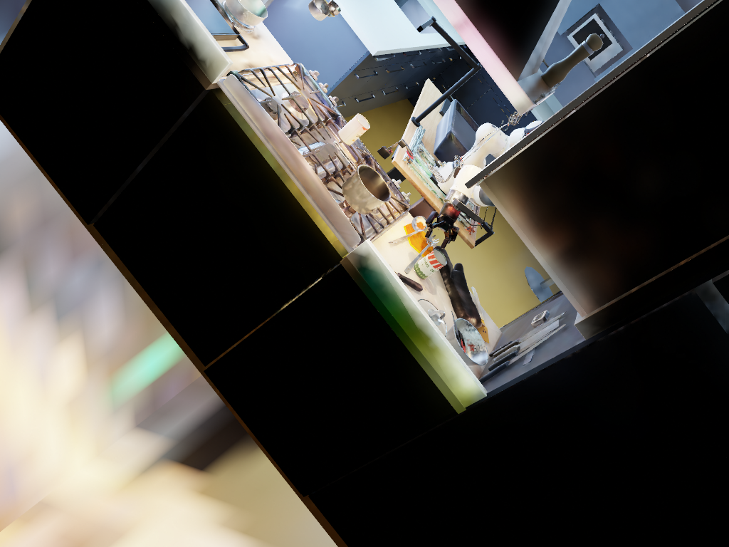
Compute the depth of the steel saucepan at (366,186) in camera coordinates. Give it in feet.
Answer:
~8.3 feet.
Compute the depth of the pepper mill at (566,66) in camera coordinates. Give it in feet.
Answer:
~7.2 feet.
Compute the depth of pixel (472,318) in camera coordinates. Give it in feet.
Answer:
~8.8 feet.
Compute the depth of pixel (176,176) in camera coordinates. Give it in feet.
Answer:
~8.2 feet.
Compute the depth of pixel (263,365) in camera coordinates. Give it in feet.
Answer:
~8.6 feet.
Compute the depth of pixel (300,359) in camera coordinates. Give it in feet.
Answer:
~8.3 feet.
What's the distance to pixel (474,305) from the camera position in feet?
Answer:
~9.0 feet.
